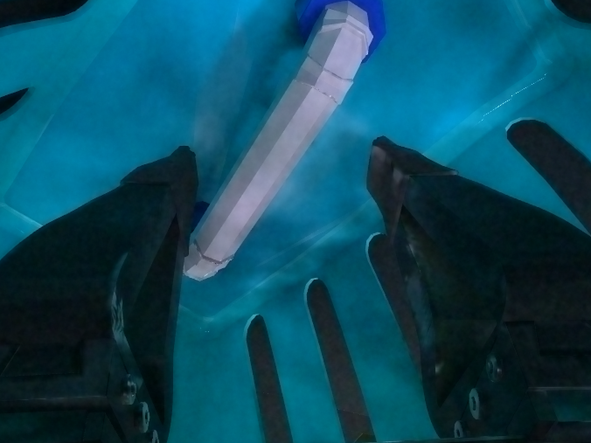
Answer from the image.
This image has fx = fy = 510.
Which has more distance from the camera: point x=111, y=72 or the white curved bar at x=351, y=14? point x=111, y=72
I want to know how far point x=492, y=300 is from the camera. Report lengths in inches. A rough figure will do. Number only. 3
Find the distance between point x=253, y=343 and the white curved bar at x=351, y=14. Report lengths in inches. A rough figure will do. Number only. 6
